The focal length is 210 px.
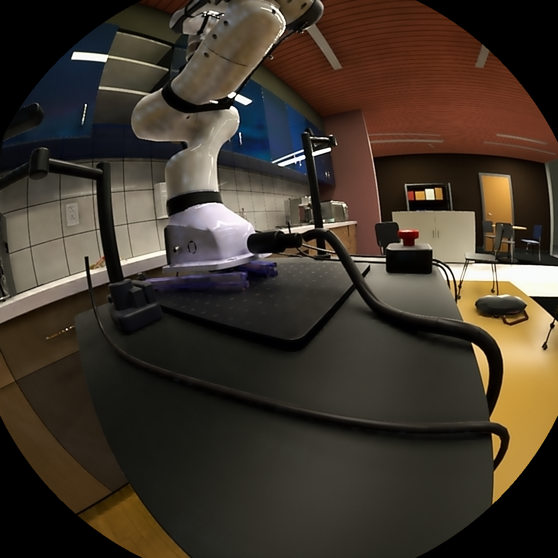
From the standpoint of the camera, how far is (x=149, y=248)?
44.94 inches

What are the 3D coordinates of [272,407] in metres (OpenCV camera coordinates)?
(-0.004, 0.073, 0.107)

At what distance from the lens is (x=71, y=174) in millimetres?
157

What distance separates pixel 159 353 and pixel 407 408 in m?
0.213

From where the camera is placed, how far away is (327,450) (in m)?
0.078

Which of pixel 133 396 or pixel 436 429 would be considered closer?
pixel 436 429

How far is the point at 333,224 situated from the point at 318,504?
7.036 ft

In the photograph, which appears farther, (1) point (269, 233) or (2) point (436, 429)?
(1) point (269, 233)

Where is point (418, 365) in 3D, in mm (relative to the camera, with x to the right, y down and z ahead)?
(98, 61, 120)

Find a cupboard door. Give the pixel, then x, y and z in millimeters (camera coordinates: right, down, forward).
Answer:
(283, 133), at (38, -1366, 1696)

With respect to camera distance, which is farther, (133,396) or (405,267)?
(405,267)

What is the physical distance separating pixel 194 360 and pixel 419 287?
0.296m

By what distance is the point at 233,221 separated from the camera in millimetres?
351

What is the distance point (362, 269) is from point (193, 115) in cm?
44.5

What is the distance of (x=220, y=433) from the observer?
94 mm

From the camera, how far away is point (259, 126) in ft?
4.610

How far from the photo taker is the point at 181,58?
0.623 meters

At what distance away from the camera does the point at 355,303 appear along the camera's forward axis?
250mm
